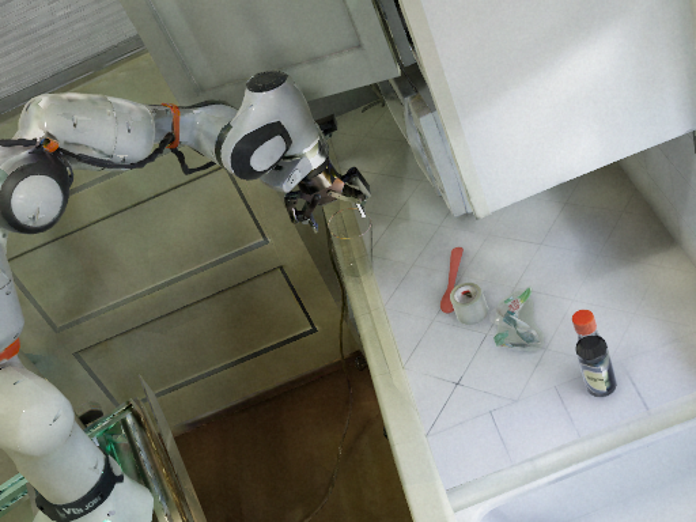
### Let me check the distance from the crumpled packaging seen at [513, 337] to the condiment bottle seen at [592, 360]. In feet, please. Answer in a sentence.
As the crow flies, the crumpled packaging seen at [513, 337] to the condiment bottle seen at [592, 360] is 0.7 ft.

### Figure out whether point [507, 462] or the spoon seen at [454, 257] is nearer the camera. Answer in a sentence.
In this photo, of the spoon seen at [454, 257] and point [507, 462], the one closer to the camera is point [507, 462].

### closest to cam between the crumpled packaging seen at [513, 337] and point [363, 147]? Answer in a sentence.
Comparing the crumpled packaging seen at [513, 337] and point [363, 147], the smaller distance from the camera belongs to the crumpled packaging seen at [513, 337].

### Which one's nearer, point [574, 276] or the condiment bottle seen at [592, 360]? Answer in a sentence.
Of point [574, 276] and the condiment bottle seen at [592, 360], the shallower in depth is the condiment bottle seen at [592, 360].

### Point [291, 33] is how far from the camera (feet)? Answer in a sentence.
Point [291, 33] is at a depth of 5.1 ft.

